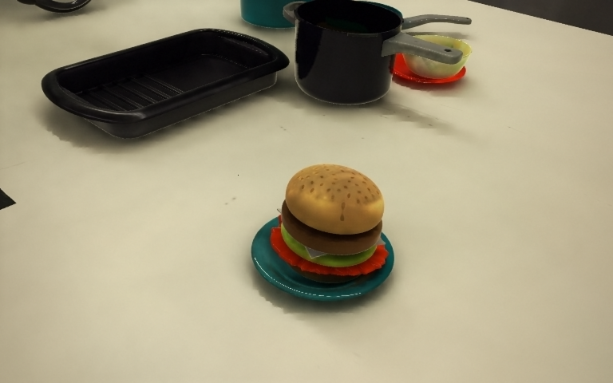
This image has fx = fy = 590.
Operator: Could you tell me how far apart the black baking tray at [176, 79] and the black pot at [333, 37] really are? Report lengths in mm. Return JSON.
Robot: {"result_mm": 193}
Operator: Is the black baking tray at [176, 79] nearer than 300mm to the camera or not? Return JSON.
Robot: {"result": false}
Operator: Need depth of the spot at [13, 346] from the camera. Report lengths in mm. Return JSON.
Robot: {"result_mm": 343}
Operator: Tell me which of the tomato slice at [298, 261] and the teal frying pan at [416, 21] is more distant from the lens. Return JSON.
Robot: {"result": "teal frying pan"}
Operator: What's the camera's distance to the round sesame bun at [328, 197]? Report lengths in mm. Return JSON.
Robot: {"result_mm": 360}
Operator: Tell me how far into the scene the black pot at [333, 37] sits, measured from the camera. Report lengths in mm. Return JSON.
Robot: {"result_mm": 582}
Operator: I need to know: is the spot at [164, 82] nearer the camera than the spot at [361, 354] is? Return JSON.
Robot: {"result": false}
